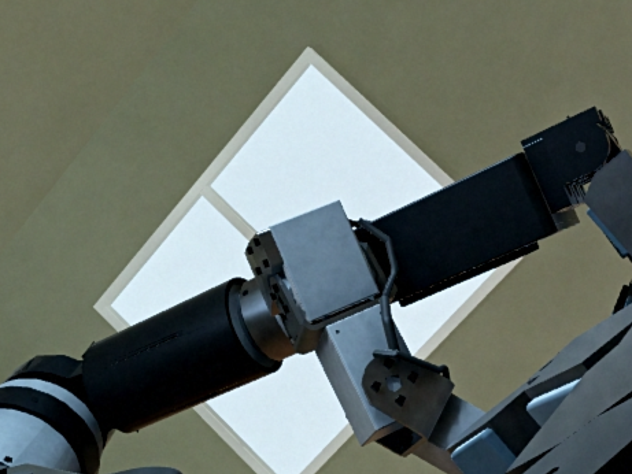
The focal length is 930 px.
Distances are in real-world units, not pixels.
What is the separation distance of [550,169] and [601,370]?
26.0cm

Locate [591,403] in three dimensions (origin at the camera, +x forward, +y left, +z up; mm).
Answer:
(88, -26, -16)

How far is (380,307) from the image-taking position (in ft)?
1.110

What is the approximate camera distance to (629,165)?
1.128 feet

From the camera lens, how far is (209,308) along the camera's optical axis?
1.436ft

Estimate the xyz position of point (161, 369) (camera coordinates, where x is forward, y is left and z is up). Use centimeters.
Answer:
(44.3, 7.3, -6.3)

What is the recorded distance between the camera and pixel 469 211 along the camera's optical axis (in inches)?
14.20

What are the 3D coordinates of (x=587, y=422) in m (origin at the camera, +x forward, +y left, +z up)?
(0.079, -0.024, -0.016)

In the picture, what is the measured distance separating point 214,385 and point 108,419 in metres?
0.060

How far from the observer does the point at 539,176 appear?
0.357 m

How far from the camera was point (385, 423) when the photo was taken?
32.4 cm

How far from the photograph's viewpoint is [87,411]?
1.530ft

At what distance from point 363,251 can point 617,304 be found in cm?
12.9

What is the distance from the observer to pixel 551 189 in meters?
0.355

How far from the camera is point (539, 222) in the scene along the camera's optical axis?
351mm

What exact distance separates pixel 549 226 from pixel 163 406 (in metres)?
0.211
